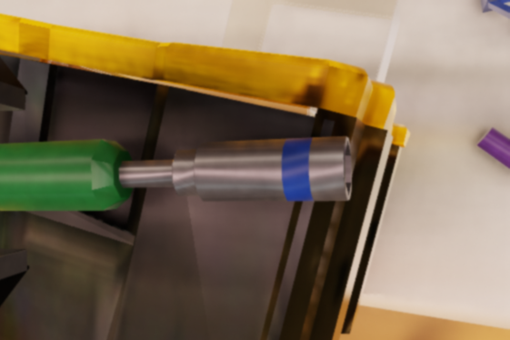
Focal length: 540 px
The range from the camera to the driver @ [59, 185] is 17.6 centimeters.
The maximum extent of the socket @ [297, 170] is roughly 4.9 centimeters.
The camera sees the socket @ [297, 170] at a depth of 15.5 centimeters.
The socket @ [297, 170] is approximately 1.9 centimeters in width.
